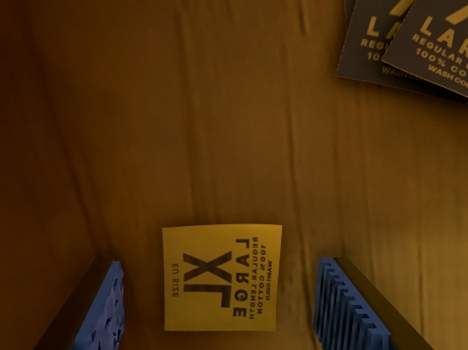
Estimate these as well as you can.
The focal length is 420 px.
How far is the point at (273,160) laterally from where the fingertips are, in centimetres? 1.6 centimetres to the right
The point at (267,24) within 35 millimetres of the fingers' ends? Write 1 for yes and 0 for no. 0
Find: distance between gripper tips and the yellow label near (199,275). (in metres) about 0.013 metres
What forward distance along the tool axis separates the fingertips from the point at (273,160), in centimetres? about 1.3 centimetres
